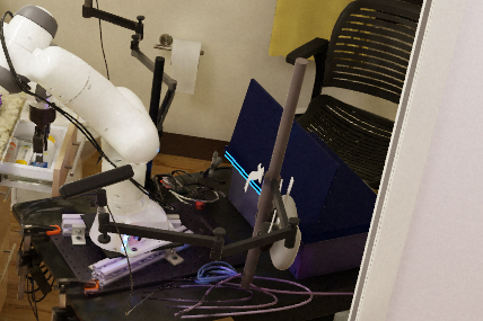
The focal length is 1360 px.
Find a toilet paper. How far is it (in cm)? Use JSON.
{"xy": [179, 63], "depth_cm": 494.5}
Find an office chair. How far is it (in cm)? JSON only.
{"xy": [357, 142], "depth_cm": 461.6}
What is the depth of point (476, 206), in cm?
242.7
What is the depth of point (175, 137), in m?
5.254
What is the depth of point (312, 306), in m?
3.514
